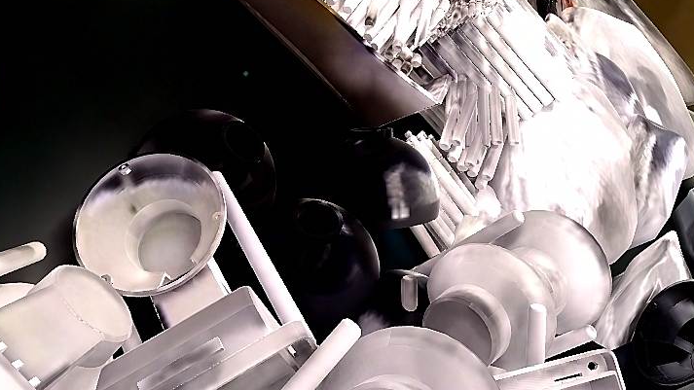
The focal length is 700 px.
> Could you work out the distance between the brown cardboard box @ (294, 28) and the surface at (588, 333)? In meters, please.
Straight line: 0.36 m.
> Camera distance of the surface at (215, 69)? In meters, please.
The surface at (215, 69) sits about 0.56 m away.
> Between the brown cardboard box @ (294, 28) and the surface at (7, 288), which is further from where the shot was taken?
That would be the brown cardboard box @ (294, 28).
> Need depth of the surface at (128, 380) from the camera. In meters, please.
Somewhere near 0.27 m.
